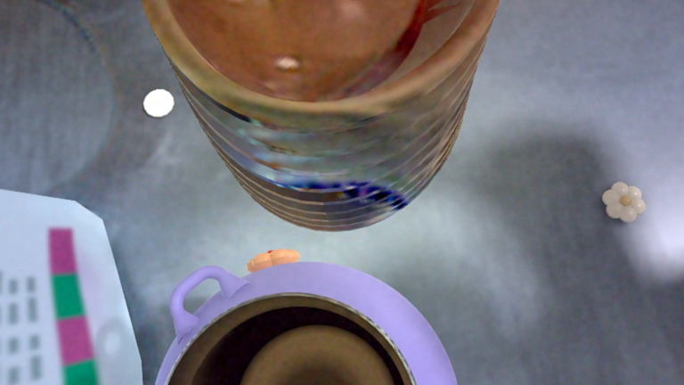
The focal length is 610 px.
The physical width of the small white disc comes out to 1.6 cm.
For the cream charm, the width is 2.0 cm.
